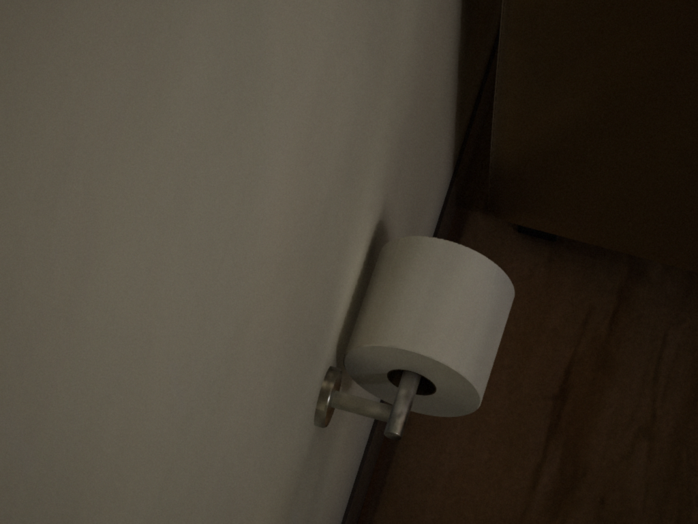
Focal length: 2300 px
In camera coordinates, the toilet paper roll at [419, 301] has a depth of 6 feet.
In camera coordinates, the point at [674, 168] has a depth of 7 feet.
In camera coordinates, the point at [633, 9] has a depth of 6 feet.
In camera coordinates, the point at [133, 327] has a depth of 4 feet.
